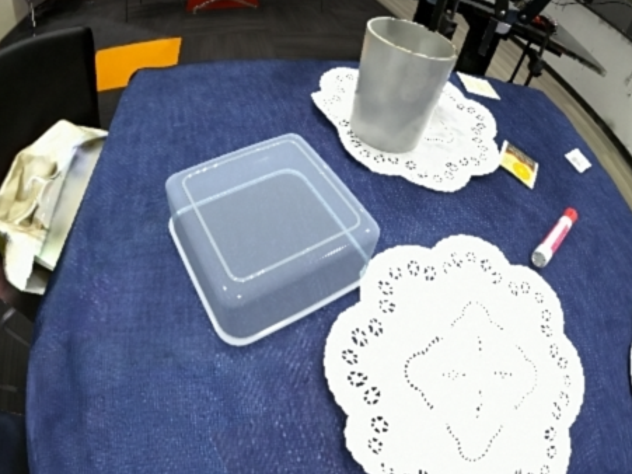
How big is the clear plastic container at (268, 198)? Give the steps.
Physical size ~ 13.4 cm
Edge pixels: (187, 270), (351, 192)
Size in pixels = sqrt((351 - 187)**2 + (270 - 192)**2) = 182 px
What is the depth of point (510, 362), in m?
0.227
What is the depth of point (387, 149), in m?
0.343
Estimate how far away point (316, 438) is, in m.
0.206
